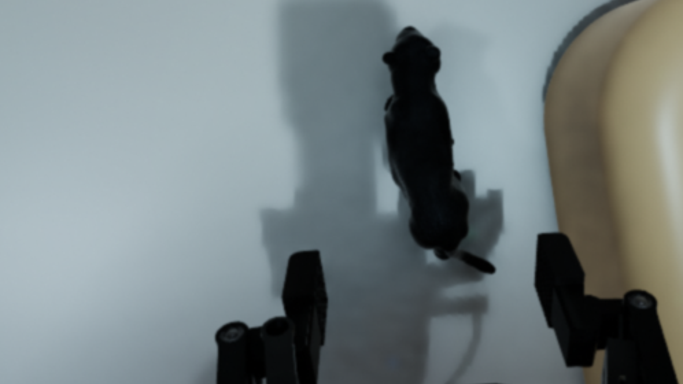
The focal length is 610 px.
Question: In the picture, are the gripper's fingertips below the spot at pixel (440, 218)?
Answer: Yes

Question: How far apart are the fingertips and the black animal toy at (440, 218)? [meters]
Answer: 0.059 meters

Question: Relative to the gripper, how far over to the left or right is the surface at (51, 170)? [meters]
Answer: Left by 0.159 meters

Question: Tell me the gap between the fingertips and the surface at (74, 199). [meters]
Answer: 0.188 meters

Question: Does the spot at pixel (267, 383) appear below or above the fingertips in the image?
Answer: Below

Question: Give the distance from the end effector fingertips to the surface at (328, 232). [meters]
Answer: 0.118 meters

